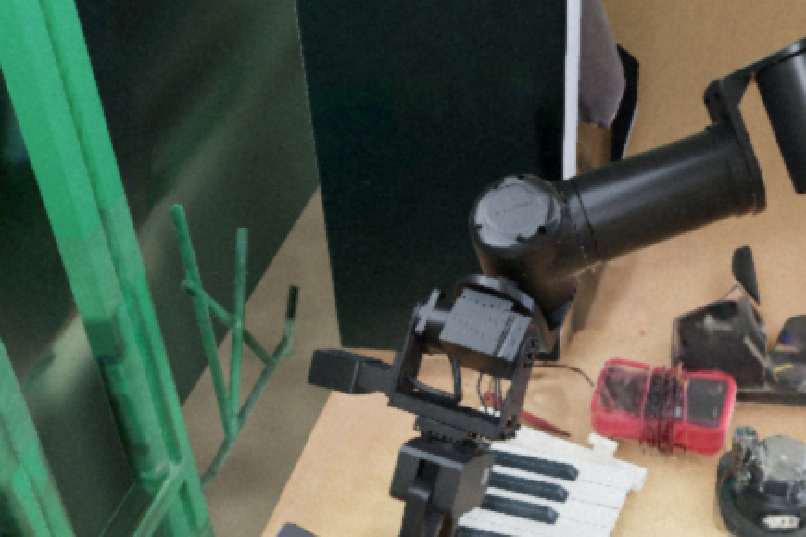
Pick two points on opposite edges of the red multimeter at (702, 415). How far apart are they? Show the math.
Physical size ≈ 6.9 cm
Endpoints: (658, 407), (729, 421)
Size in the image = √((729 − 658)² + (421 − 407)²) = 72 px
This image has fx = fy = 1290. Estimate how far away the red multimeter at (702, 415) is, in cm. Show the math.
Depth = focal length × physical size / size in the image = 1290 × 6.9 / 72 = 123.6 cm
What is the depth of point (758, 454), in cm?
116.3
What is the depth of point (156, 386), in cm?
108.2
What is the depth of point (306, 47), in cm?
110.5
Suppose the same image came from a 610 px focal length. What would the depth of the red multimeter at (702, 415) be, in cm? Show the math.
Depth = focal length × physical size / size in the image = 610 × 6.9 / 72 = 58.5 cm
